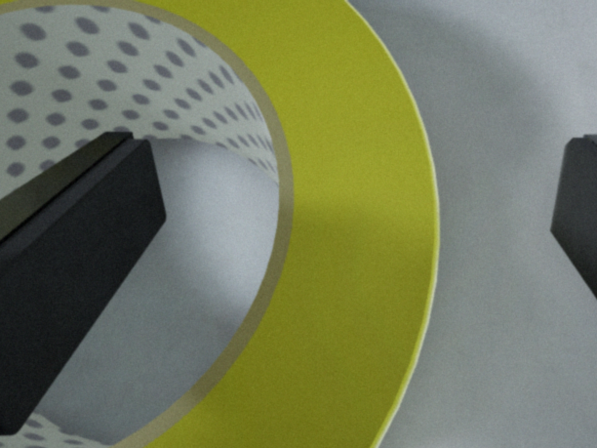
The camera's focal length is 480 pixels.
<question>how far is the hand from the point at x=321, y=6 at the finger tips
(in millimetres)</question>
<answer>Approximately 33 mm.</answer>
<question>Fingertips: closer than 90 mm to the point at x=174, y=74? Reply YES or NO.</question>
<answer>YES</answer>
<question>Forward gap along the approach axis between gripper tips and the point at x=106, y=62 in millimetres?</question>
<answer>About 33 mm along the axis.</answer>
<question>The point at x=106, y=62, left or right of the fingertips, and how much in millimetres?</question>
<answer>It comes to 52 mm to the left.</answer>
